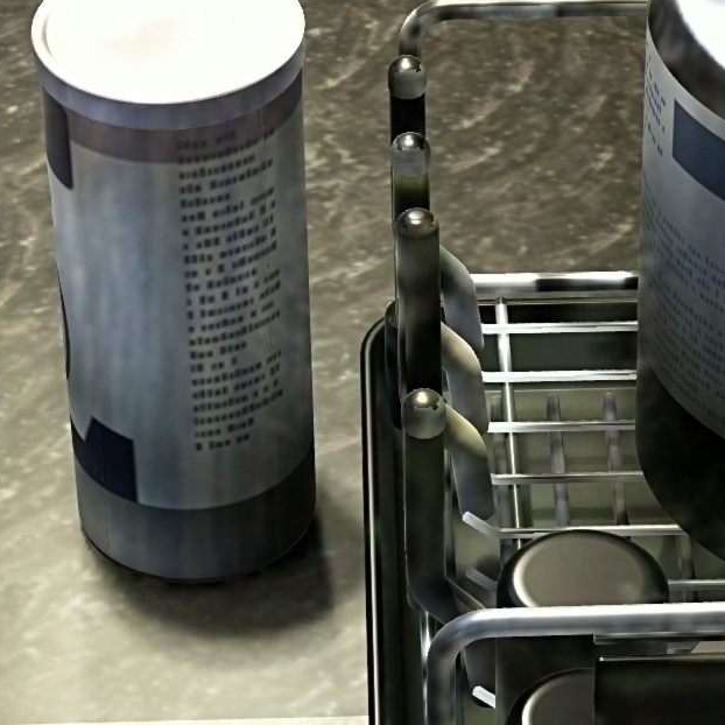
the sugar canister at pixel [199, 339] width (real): 73 mm
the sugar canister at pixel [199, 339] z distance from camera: 1009 mm
